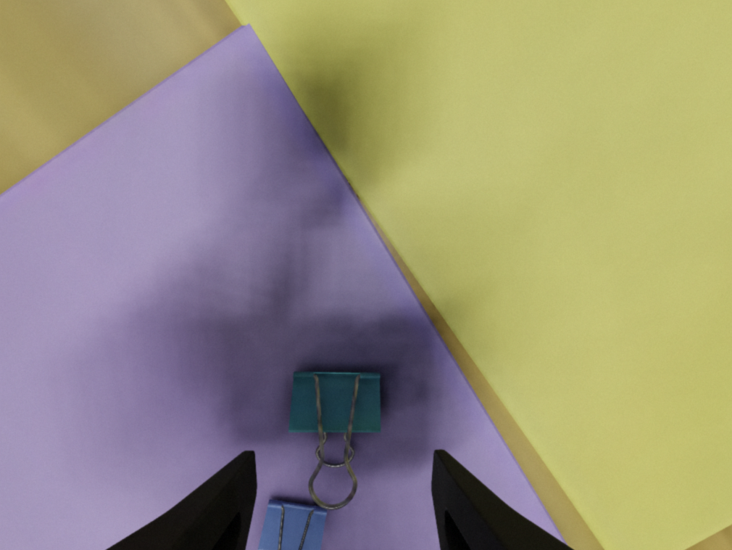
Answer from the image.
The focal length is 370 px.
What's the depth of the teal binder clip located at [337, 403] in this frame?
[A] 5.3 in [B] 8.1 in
A
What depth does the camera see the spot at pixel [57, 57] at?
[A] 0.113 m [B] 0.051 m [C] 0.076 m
A
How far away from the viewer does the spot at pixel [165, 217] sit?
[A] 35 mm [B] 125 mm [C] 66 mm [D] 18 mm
B
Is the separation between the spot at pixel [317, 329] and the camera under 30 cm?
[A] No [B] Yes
B
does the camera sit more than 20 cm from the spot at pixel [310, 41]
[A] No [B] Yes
A
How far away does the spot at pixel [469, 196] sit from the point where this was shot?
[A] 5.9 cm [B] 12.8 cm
B
